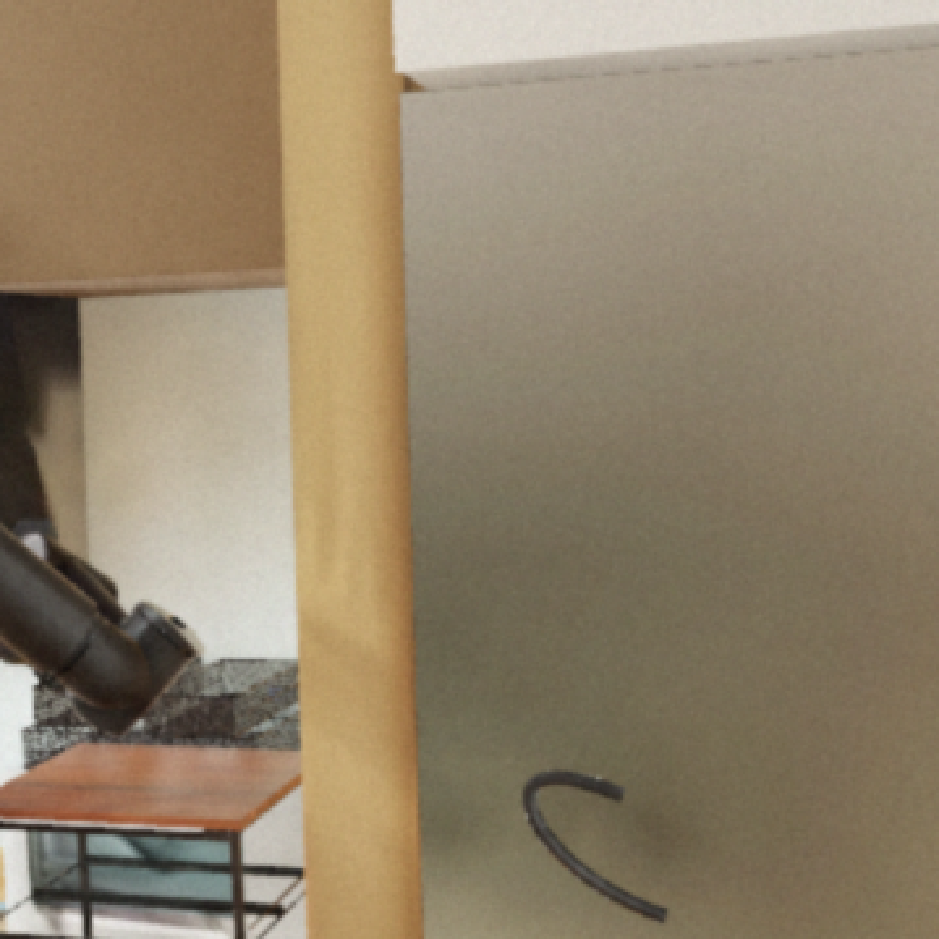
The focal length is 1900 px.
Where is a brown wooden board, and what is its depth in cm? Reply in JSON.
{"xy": [82, 791], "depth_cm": 196.0}
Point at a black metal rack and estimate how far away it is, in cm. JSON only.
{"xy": [210, 906], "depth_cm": 199.2}
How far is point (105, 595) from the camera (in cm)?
202.7
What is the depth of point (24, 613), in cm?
177.8
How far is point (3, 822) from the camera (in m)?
1.901
